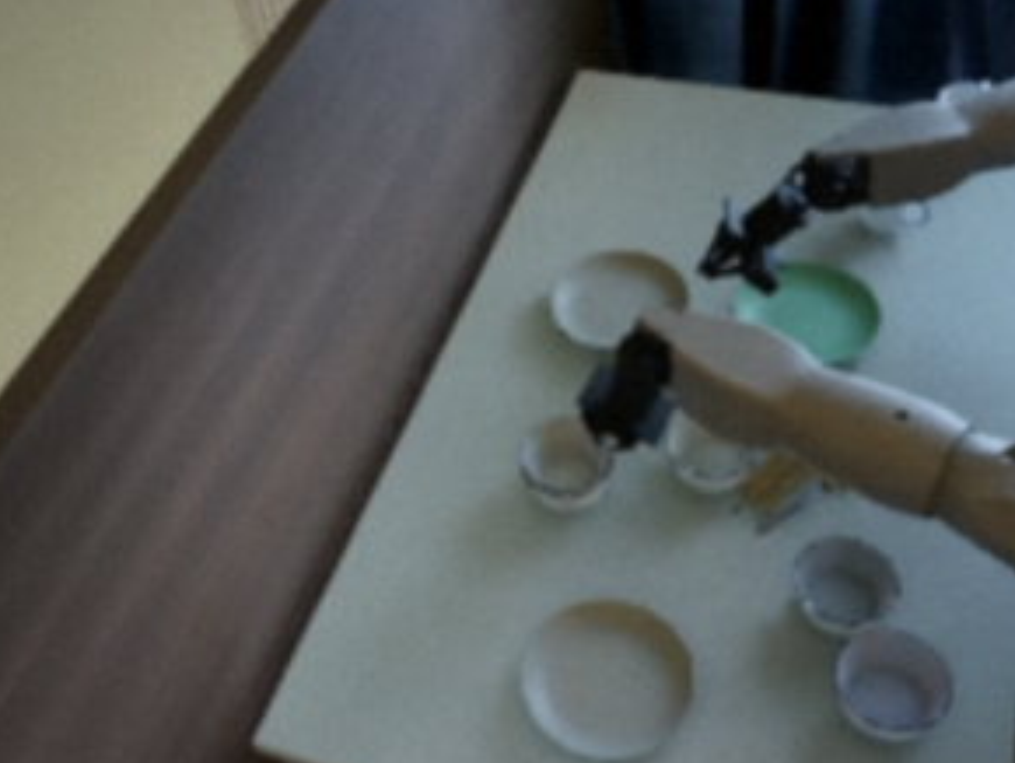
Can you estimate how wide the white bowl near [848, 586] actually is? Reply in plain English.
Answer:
roughly 0.11 metres
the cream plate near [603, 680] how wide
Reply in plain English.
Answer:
roughly 0.20 metres
